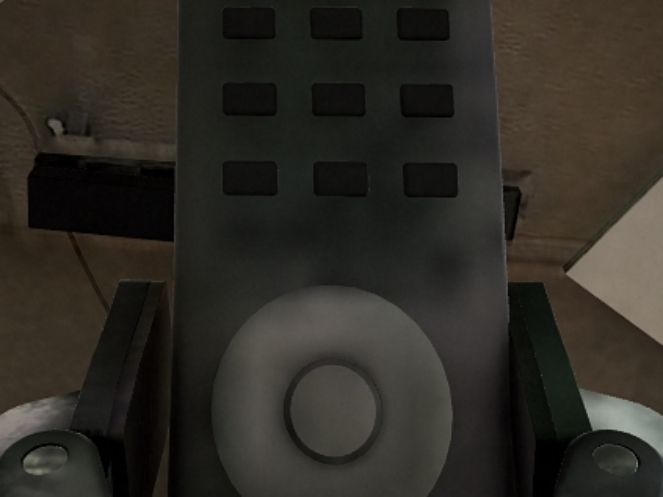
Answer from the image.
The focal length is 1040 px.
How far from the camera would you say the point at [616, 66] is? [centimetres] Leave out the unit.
135.3
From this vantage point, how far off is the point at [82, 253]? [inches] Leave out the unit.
58.5
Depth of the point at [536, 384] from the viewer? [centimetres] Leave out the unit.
13.7
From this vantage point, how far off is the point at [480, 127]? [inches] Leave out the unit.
6.1
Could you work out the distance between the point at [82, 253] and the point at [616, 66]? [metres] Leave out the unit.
0.780
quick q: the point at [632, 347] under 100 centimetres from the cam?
no
